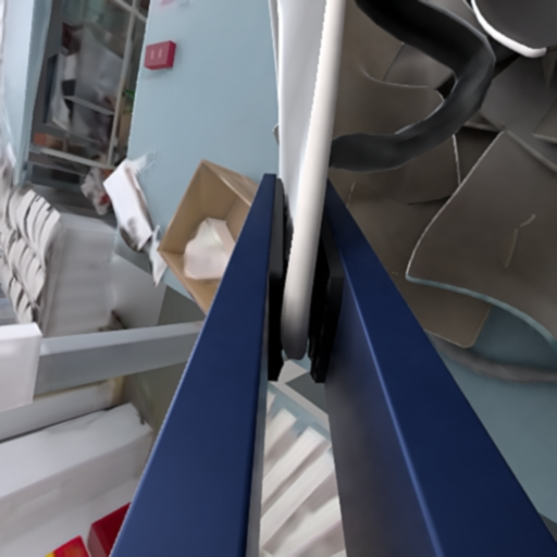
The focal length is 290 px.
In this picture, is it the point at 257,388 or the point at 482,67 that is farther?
the point at 482,67

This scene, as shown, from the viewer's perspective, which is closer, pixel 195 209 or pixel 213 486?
pixel 213 486

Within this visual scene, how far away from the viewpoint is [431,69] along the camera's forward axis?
30.0 cm

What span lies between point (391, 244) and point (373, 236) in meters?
0.020

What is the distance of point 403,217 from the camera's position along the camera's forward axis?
31.9cm

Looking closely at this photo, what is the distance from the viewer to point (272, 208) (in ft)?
0.199

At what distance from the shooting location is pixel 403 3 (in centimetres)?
13.9

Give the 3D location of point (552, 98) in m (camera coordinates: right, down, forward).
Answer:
(0.229, -0.151, 0.244)

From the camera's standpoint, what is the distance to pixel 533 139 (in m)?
0.243

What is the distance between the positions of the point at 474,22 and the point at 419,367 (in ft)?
1.268

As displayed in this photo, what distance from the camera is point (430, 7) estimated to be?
14.0 centimetres

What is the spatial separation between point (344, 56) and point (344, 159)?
0.939ft

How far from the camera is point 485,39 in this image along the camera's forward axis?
0.476 ft

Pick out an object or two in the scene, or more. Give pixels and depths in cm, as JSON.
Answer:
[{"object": "red box", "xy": [155, 58], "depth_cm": 68.6}]

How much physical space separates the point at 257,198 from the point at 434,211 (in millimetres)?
300

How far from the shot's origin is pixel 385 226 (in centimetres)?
32.2

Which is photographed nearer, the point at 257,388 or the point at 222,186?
the point at 257,388

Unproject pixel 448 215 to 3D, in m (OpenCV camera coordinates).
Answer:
(0.159, -0.058, 0.271)
